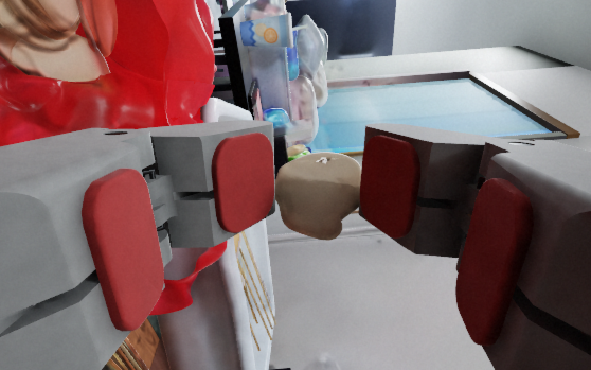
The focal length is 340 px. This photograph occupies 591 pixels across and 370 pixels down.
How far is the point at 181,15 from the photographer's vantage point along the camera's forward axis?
239 millimetres

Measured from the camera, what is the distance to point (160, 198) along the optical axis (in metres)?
0.100

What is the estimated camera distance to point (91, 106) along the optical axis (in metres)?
0.239

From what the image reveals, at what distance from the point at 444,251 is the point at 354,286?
3.587 ft

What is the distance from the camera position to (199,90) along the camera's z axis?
270mm

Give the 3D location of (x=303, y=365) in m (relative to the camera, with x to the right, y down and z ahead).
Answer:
(0.025, 0.518, 0.883)

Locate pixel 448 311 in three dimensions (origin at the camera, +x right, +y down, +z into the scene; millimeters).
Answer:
(489, 409, 998)

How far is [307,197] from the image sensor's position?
143 mm

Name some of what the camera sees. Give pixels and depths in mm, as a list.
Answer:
- food slice (311,210): 134 mm

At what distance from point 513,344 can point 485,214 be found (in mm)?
24

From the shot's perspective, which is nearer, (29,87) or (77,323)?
(77,323)

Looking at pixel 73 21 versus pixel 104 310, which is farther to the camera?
pixel 73 21

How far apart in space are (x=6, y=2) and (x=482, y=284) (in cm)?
24.3

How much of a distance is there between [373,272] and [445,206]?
1.149 meters

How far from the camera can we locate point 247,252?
20.46 inches

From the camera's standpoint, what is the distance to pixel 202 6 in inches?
11.51

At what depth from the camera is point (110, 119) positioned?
0.246m
